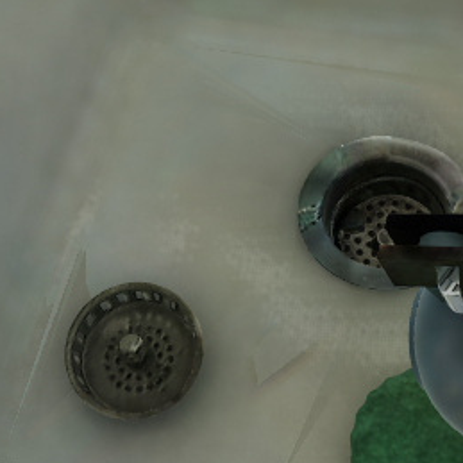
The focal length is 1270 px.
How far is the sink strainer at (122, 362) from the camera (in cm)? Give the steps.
Real size ≈ 8.3 cm
Edges: (84, 401), (184, 301)
Apparent size = √((184 − 84)² + (401 − 301)²) = 141 px
Distance = focal length × real size ÷ apparent size = 1270 × 8.3 ÷ 141 = 74.8 cm
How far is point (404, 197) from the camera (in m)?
0.877
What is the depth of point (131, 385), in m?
0.765
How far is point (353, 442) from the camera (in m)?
0.704
